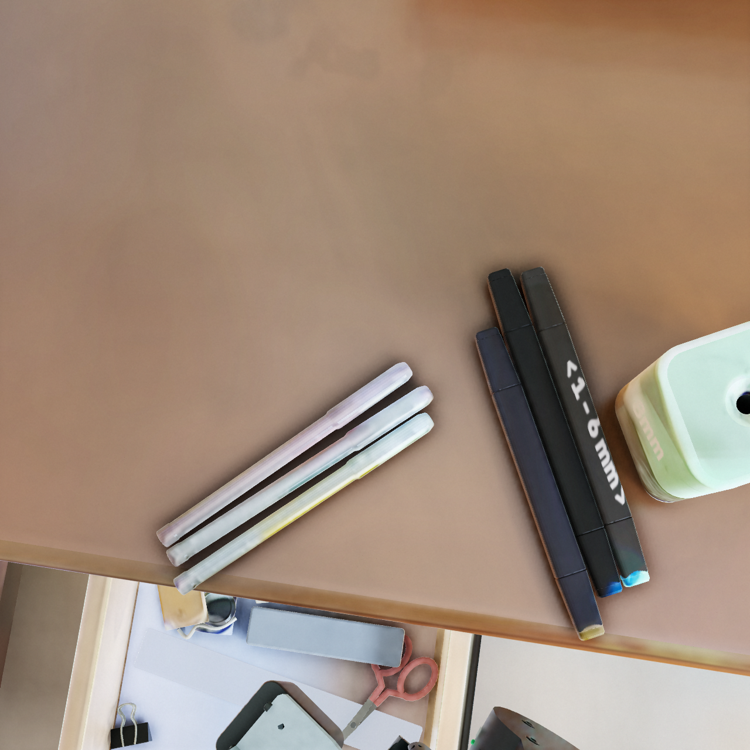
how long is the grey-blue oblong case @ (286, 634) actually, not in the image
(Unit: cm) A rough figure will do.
approx. 11 cm
